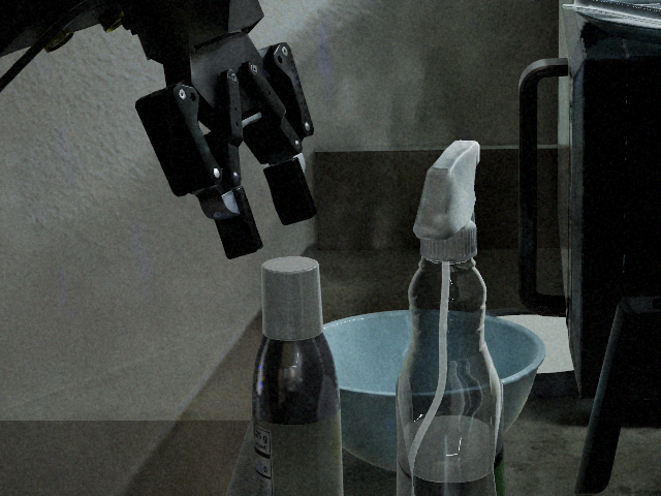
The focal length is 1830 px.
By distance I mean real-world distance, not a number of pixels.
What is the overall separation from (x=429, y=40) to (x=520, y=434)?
561mm

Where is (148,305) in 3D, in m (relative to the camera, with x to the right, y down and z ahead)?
(-0.189, 0.060, 1.907)

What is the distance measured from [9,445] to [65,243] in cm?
23.8

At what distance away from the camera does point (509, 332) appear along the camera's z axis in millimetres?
1351

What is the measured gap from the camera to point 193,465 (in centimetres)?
195.2

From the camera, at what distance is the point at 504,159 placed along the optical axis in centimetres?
181.4

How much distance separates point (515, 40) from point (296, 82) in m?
0.73

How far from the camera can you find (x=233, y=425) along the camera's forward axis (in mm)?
1935

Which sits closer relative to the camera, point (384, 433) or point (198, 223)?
point (384, 433)

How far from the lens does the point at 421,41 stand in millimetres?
1806

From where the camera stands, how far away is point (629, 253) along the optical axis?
4.357ft

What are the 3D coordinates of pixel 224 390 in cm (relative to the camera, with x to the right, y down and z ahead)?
(-11.1, 14.9, 192.5)

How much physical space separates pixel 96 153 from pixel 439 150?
349mm

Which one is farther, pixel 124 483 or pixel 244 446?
pixel 124 483

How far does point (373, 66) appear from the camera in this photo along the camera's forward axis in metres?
1.82

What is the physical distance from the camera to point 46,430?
1.96m

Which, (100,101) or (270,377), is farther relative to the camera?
(100,101)
